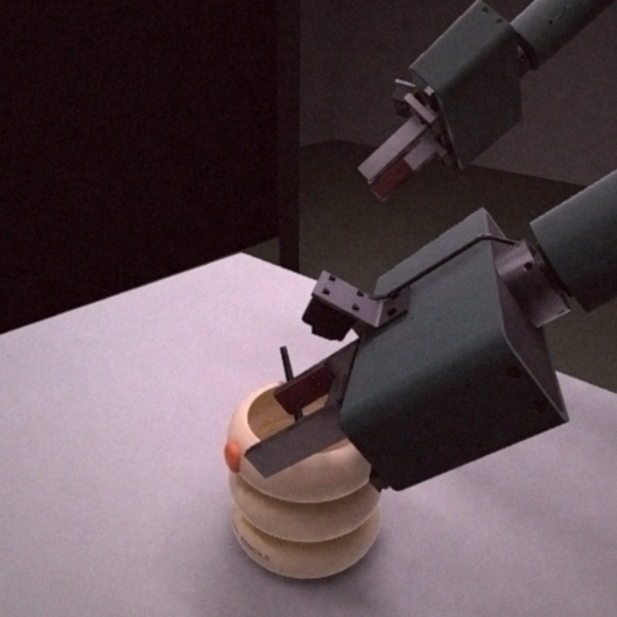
The front-to-back separation from point 216,406 back to point 38,84 is 1270 millimeters.
The distance of point 414,351 from point 537,378 is about 48 millimeters.
From the viewpoint of this photo, point 537,378 is 208 millimeters away.
The photo places point 33,272 at a depth of 1987 millimeters.
